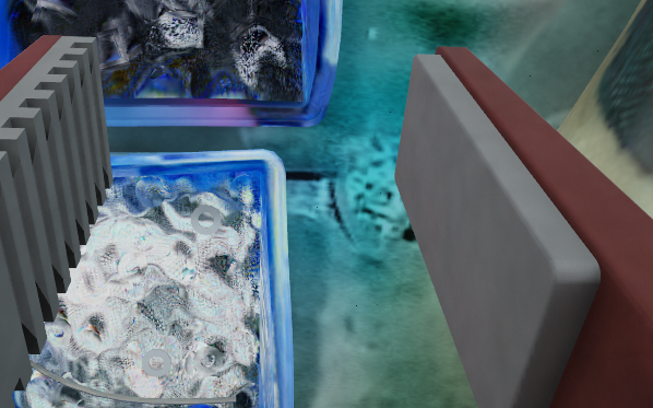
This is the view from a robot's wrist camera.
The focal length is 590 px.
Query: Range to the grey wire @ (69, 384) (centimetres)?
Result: Close to 22.6 cm.
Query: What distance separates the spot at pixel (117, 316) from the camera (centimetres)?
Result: About 23.5 cm from the camera.
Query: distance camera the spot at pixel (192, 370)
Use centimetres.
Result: Roughly 24.4 cm from the viewpoint.
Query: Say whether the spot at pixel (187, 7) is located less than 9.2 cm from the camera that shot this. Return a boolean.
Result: False
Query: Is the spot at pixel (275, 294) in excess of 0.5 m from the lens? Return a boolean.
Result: False
